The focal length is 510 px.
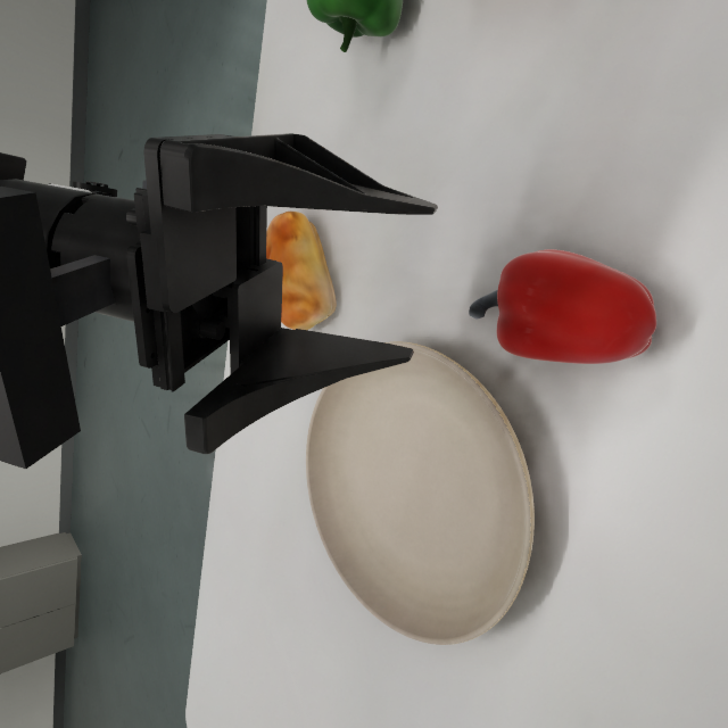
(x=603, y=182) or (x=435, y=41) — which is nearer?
(x=603, y=182)

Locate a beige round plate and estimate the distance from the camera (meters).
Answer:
(433, 464), 0.384 meters

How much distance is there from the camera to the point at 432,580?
0.390m

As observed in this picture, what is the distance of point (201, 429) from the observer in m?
0.211

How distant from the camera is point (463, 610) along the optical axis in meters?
0.362

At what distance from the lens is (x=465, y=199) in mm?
359

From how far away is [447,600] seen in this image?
37.7 centimetres

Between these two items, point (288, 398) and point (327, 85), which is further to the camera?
point (327, 85)

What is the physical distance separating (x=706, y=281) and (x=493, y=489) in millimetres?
179

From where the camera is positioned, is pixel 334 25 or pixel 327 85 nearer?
pixel 334 25

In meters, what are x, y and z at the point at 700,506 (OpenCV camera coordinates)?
(0.175, 0.074, 0.263)

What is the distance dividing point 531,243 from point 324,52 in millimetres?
289

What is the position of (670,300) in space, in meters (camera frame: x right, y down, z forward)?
(0.163, -0.034, 0.269)

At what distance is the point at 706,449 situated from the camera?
0.259m

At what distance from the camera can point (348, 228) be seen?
0.450m

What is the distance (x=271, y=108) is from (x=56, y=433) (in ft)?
1.483

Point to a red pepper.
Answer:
(590, 297)

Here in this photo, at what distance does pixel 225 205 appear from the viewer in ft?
0.594

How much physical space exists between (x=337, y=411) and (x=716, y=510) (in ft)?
0.927
